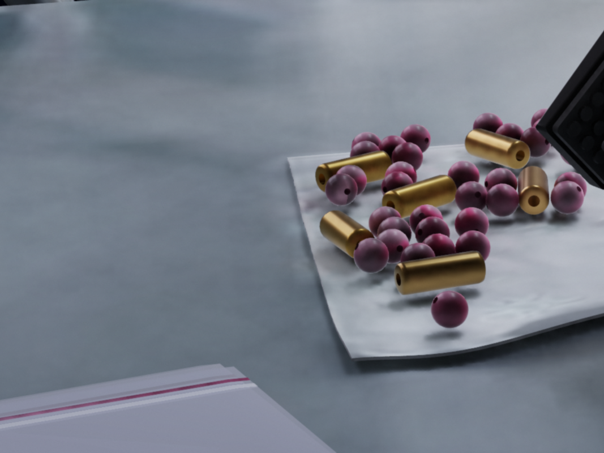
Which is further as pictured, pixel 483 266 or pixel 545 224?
pixel 545 224

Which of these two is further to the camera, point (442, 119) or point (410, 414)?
point (442, 119)

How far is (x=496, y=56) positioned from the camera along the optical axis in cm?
86.4

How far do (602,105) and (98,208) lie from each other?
0.540ft

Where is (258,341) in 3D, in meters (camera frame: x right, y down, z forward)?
(-0.009, 0.024, 0.618)

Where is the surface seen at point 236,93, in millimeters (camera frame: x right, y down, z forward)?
(-19, -38, 837)

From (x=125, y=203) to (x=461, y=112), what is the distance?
116 mm

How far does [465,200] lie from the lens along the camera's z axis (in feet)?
2.256

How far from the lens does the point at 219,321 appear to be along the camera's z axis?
0.633 meters

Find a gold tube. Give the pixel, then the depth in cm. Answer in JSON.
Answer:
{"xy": [474, 144], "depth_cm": 73.7}

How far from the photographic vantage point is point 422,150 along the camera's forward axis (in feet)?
2.444

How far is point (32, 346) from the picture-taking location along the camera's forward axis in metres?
0.623

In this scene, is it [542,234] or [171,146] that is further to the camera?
[171,146]

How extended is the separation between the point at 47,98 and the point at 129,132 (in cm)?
5.3

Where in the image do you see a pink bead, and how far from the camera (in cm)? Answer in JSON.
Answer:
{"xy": [453, 310], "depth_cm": 60.6}

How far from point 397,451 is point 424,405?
0.084 ft

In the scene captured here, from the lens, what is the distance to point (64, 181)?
754 millimetres

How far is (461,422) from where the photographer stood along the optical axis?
56.3cm

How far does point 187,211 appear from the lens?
71.9 cm
